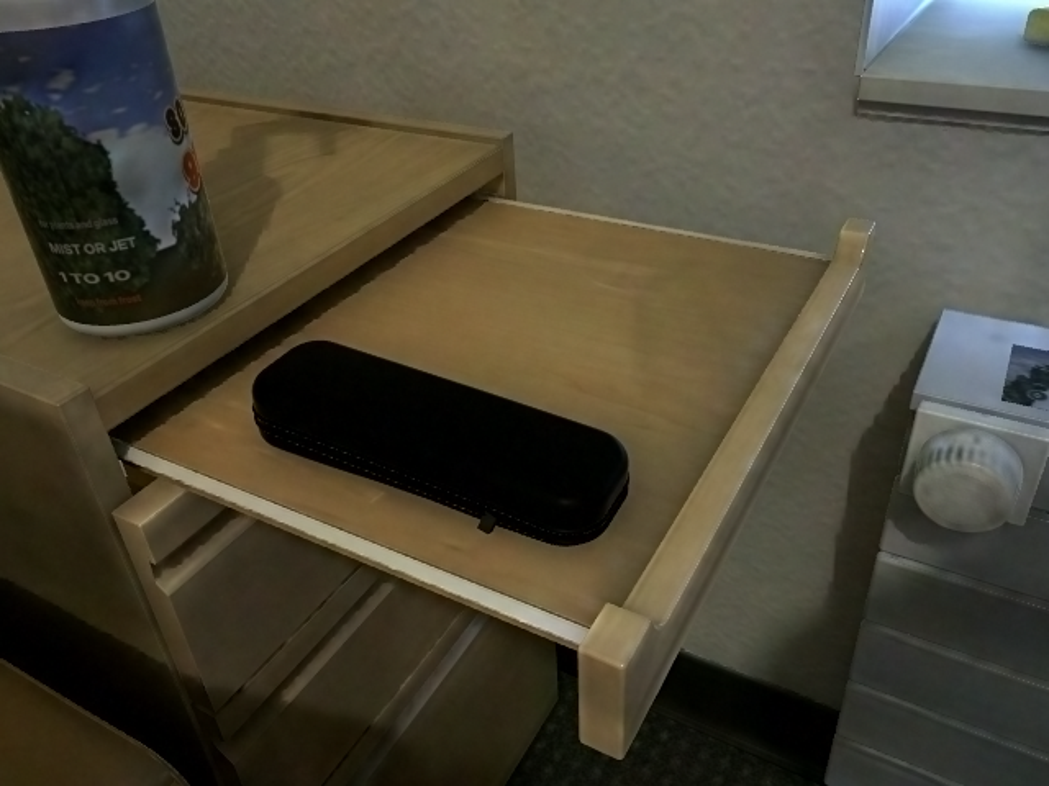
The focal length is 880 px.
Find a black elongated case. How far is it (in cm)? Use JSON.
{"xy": [551, 454], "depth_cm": 36.5}
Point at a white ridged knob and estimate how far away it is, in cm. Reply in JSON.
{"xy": [972, 485], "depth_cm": 53.8}
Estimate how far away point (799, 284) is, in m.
0.531
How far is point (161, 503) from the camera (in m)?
0.421
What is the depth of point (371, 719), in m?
0.643
